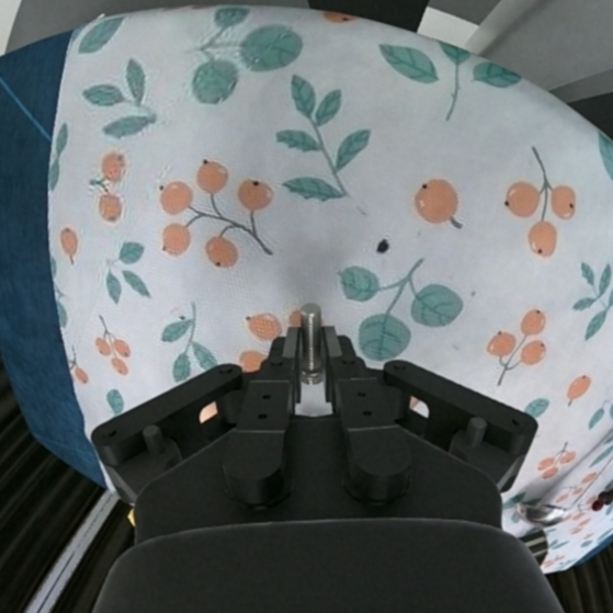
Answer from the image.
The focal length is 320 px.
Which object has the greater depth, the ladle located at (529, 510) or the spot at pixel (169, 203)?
Looks like the ladle located at (529, 510).

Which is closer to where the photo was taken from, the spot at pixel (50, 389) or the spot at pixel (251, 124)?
The spot at pixel (251, 124) is nearer.

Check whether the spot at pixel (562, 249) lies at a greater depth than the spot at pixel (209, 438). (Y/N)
Y.

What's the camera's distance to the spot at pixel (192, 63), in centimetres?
I'd estimate 14.4 cm.

